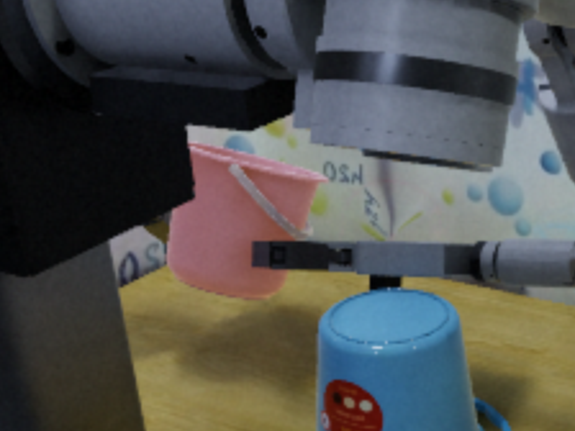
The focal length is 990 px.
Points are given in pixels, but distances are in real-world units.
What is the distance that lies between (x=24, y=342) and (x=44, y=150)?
0.598 ft

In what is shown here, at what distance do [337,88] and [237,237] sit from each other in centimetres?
78.5

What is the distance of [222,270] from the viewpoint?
1.28 metres

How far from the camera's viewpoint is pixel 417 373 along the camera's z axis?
99.3 cm

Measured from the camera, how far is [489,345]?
4.329 feet

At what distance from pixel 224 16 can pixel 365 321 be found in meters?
0.57

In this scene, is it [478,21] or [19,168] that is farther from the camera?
[19,168]

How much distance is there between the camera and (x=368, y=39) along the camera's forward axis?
18.87 inches

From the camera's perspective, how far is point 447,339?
1.01 meters

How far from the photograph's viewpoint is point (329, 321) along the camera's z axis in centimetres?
105.1

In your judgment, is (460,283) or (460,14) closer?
(460,14)

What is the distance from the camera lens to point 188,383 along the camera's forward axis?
131.7cm

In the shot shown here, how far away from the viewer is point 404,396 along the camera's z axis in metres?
1.00

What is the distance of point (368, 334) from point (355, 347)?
29mm

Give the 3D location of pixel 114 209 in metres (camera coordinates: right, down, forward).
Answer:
(-0.123, -0.004, 0.734)

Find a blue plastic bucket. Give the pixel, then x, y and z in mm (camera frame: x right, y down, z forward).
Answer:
(414, 419), at (130, 209, 1003)

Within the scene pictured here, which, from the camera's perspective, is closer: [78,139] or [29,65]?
[29,65]

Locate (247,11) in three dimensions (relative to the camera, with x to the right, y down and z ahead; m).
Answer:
(-0.020, -0.107, 0.536)
